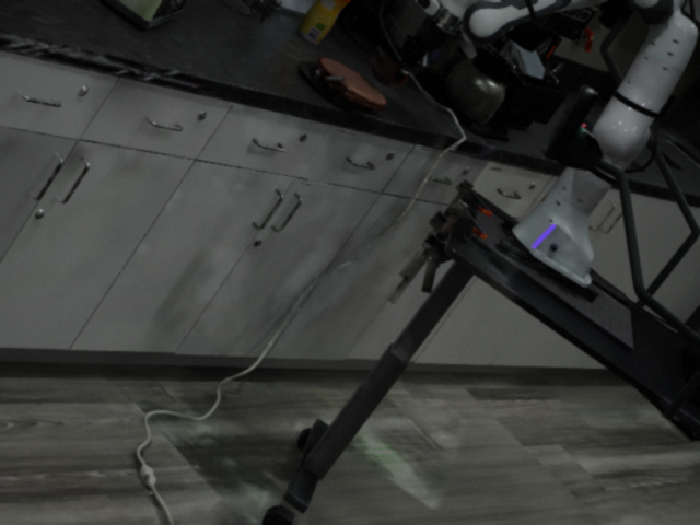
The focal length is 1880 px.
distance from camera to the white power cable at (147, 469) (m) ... 4.2
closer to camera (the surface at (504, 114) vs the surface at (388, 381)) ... surface at (388, 381)
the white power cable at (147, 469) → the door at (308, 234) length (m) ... 0.8
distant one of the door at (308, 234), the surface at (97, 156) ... door at (308, 234)
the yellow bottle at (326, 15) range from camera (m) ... 4.8
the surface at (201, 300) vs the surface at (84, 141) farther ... surface at (201, 300)
